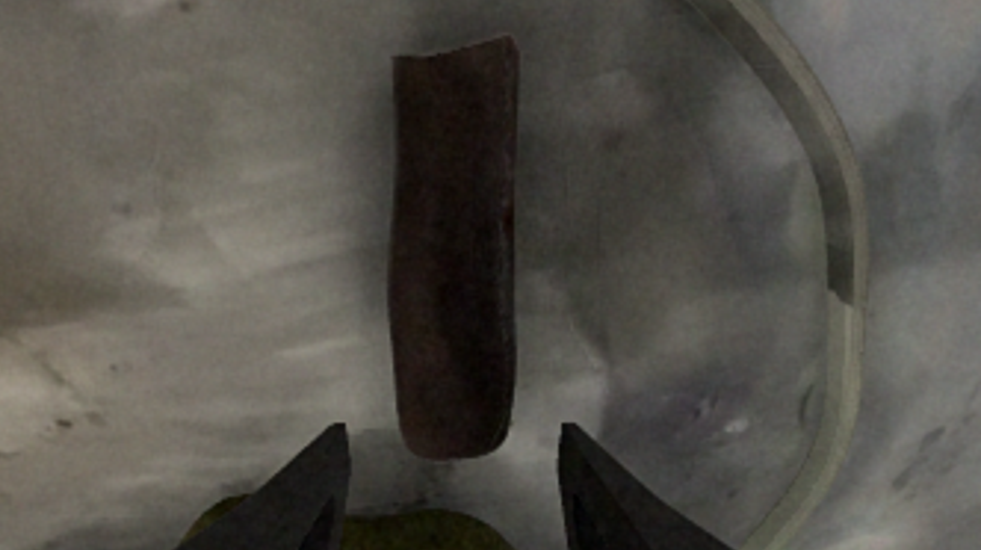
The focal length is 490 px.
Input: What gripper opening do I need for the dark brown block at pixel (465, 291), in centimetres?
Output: 2.8
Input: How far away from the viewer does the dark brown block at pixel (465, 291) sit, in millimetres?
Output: 105
